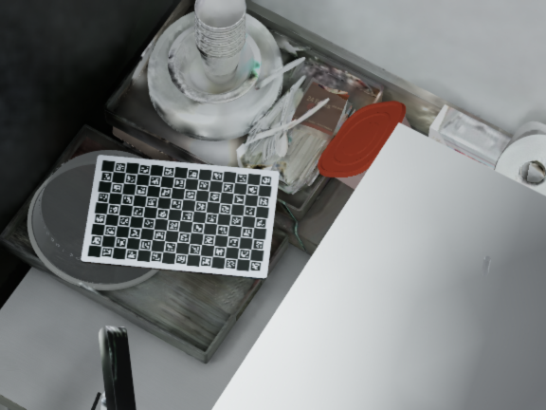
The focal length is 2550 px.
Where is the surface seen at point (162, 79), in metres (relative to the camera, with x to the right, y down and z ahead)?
(-0.186, -0.211, 4.292)

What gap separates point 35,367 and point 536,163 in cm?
86.8

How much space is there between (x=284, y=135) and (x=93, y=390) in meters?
0.529

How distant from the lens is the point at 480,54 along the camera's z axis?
408.4 centimetres

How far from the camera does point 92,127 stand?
4293 millimetres

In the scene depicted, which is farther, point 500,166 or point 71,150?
point 71,150

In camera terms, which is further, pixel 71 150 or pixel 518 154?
pixel 71 150

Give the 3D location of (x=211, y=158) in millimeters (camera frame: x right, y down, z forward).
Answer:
(-102, -78, 4260)

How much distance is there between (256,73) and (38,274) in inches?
19.38

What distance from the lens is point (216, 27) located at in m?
4.228

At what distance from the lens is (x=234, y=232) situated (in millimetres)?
4120

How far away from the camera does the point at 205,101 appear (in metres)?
4.224

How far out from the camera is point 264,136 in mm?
4206

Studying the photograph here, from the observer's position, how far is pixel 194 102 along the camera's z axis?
427.4 cm

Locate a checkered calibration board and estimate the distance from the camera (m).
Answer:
(135, 194), 4.155 m

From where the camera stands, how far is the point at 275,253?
13.712 feet

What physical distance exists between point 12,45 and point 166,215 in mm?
443
